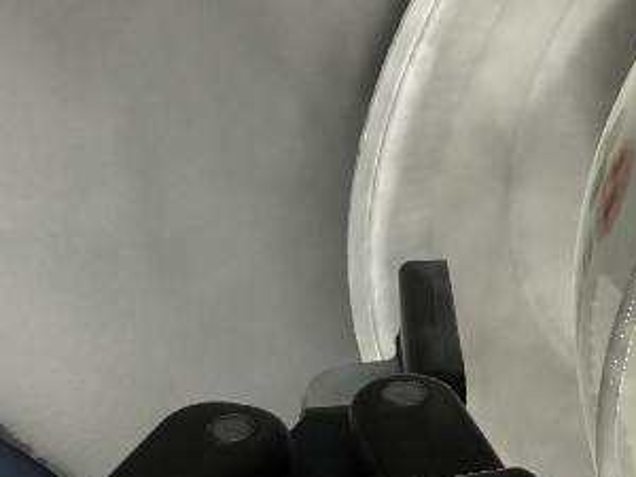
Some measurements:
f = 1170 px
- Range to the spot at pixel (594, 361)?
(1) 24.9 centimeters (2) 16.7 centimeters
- (2) 16.7 centimeters
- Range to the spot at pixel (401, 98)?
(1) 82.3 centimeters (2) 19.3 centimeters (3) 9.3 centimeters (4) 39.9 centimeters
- (2) 19.3 centimeters
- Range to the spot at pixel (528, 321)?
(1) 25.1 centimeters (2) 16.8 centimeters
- (1) 25.1 centimeters
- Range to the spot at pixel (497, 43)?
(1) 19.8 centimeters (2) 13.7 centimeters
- (1) 19.8 centimeters
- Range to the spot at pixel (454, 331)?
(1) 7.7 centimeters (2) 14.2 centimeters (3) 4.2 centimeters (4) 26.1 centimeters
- (2) 14.2 centimeters
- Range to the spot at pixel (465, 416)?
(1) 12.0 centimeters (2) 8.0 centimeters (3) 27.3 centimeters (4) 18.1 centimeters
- (1) 12.0 centimeters
